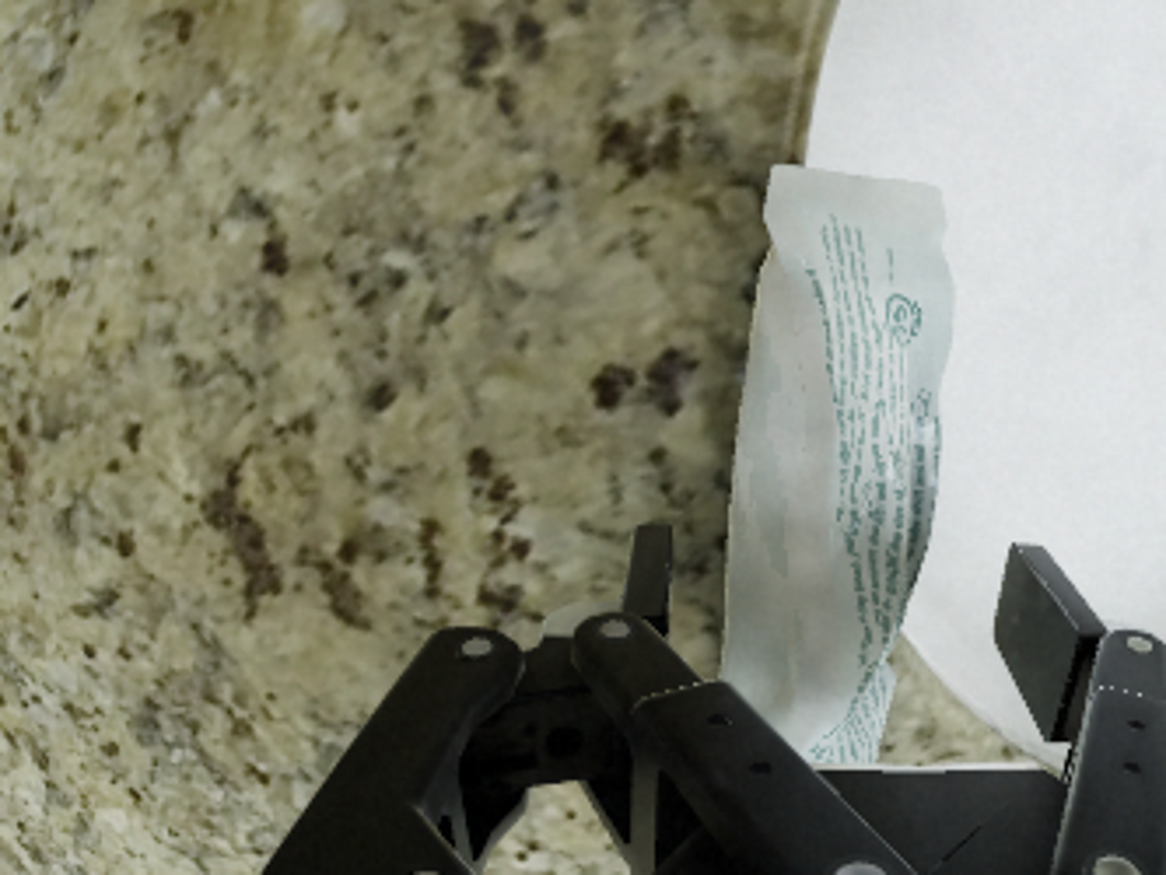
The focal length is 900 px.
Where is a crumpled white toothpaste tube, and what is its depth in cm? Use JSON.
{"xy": [873, 435], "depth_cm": 14.5}
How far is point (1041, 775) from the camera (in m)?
0.10
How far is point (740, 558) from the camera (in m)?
0.17
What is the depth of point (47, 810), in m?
0.22
